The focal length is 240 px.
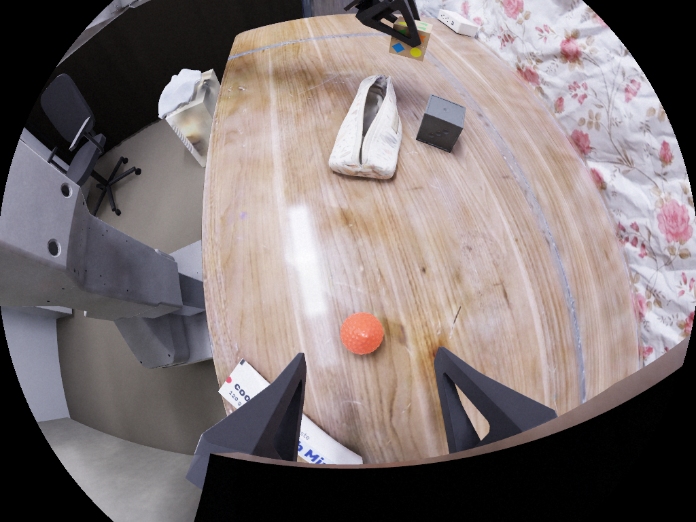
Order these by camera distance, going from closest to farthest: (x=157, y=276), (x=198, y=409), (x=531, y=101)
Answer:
(x=531, y=101) → (x=157, y=276) → (x=198, y=409)

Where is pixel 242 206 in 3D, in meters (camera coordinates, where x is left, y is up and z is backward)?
(0.132, 0.067, -0.277)

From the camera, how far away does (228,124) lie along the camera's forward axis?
320 millimetres

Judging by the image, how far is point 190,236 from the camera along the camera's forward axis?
1.196 m

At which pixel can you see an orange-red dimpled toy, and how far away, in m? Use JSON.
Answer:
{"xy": [360, 332], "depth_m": 0.188}

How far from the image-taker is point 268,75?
360 mm

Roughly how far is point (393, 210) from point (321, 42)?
0.484m

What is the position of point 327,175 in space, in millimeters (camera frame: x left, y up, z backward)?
(26, 107, -289)

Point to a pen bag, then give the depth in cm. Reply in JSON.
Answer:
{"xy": [380, 141], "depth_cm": 27.4}

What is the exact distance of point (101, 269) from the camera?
334 millimetres

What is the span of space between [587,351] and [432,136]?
40.7 centimetres

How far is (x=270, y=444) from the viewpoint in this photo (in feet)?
0.207

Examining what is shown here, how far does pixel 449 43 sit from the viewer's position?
0.422 meters

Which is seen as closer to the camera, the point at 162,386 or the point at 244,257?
the point at 244,257

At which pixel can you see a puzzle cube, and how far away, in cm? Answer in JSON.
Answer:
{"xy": [395, 44], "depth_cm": 23.3}

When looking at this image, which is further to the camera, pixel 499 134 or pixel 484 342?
pixel 499 134

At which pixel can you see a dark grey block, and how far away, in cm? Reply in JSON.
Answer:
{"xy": [440, 131], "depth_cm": 27.4}

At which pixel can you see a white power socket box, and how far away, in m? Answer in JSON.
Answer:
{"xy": [470, 30], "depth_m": 0.430}

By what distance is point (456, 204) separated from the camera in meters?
0.279

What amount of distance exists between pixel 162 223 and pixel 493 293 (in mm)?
1697

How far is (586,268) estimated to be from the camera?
25.7 centimetres

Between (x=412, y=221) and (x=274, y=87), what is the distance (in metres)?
0.347
